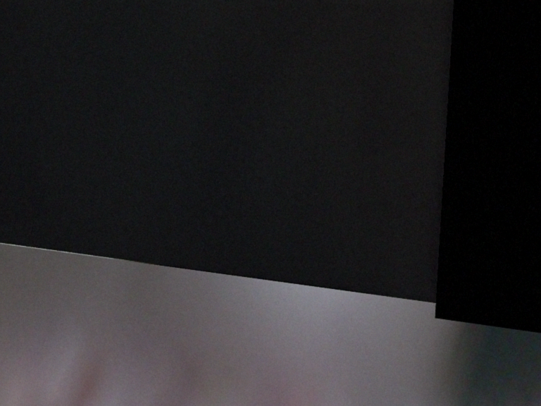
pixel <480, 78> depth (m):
2.04
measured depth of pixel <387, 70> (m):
2.19
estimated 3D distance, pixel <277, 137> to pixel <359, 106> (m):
0.25
